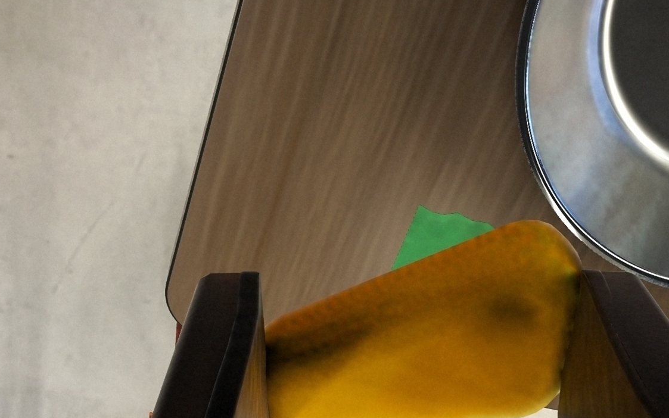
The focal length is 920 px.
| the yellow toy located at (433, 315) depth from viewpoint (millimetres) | 95 |
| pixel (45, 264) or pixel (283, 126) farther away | pixel (45, 264) |
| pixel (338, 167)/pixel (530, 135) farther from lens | pixel (338, 167) |
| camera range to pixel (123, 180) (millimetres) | 1059 |
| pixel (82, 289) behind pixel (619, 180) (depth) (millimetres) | 920 |
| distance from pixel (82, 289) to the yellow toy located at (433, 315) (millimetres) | 1103 |
